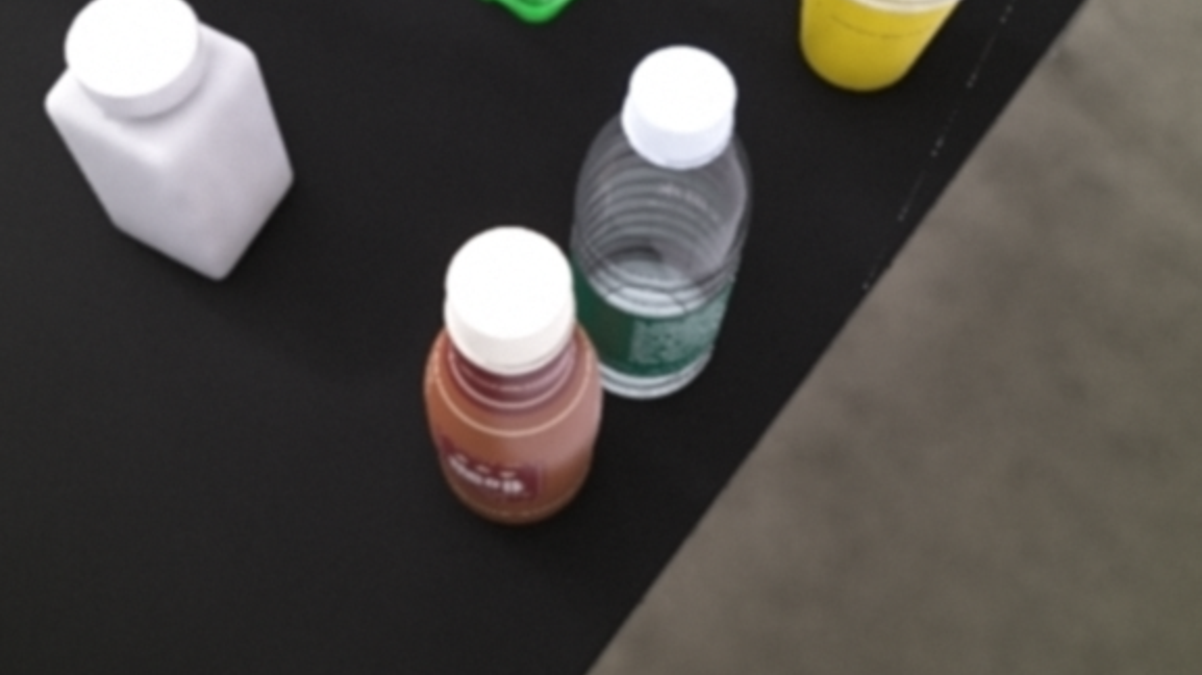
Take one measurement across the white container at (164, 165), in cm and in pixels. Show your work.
Real size ~ 7.5 cm
Edge pixels: (95, 190), (276, 126)
Size in pixels = sqrt((276 - 95)**2 + (190 - 126)**2) = 192 px
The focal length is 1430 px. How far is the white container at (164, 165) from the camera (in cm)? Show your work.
Depth = focal length * real size / size in pixels = 1430 * 7.5 / 192 = 55.9 cm
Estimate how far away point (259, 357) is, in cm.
57.2
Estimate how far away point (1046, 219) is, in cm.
143.6
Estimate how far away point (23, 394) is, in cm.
56.5
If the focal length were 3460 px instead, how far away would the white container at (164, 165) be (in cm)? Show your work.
Depth = focal length * real size / size in pixels = 3460 * 7.5 / 192 = 135.2 cm
